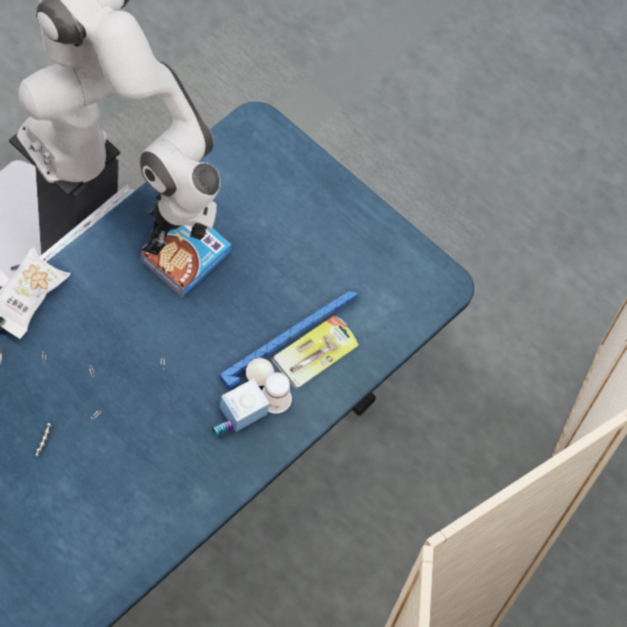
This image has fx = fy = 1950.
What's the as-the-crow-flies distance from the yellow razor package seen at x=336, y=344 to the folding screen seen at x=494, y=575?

74 centimetres

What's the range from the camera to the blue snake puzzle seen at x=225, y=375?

Roughly 444 centimetres from the viewpoint.

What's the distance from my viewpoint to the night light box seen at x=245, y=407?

The depth is 436 centimetres.

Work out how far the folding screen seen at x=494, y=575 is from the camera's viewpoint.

404 centimetres, roughly.

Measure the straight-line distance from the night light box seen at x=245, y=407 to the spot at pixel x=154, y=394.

It's about 22 centimetres.

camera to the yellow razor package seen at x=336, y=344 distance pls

It's about 450 centimetres away.

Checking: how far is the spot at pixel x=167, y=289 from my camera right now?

Roughly 454 centimetres from the viewpoint.

